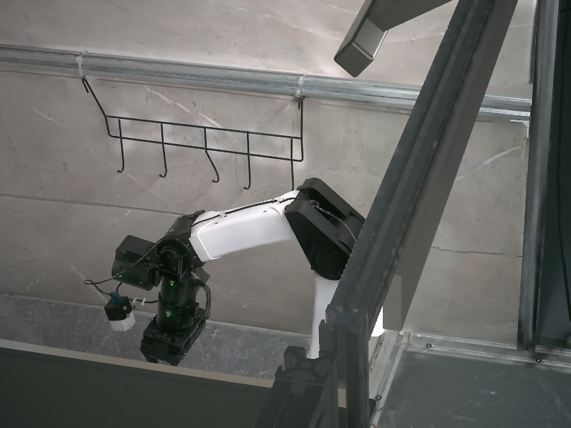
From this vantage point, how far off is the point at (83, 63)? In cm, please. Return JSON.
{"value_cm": 253}
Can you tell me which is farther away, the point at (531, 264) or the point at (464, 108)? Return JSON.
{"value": "point at (531, 264)"}
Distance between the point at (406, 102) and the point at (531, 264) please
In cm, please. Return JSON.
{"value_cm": 35}
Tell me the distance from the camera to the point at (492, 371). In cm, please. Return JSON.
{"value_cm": 257}
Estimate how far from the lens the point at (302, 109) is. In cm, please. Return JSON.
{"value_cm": 248}
